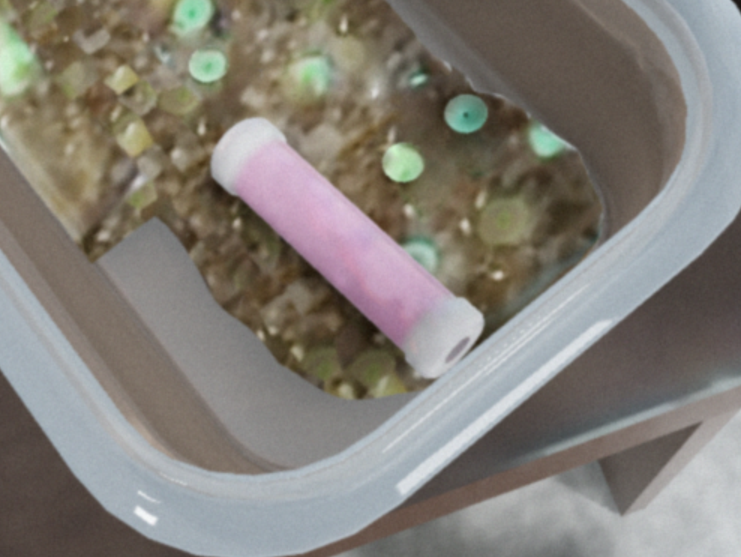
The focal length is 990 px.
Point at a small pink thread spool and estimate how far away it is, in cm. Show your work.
Position in the image: (275, 177)
Endpoints: (319, 271), (368, 219)
Apparent span = √((368 − 319)² + (271 − 219)²) = 71 px
Physical span ≈ 1.2 cm
Depth = focal length × physical span / apparent span = 990 × 1.2 / 71 = 16.7 cm
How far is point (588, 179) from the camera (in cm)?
18.0
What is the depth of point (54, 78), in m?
0.197
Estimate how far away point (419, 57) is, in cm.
19.1
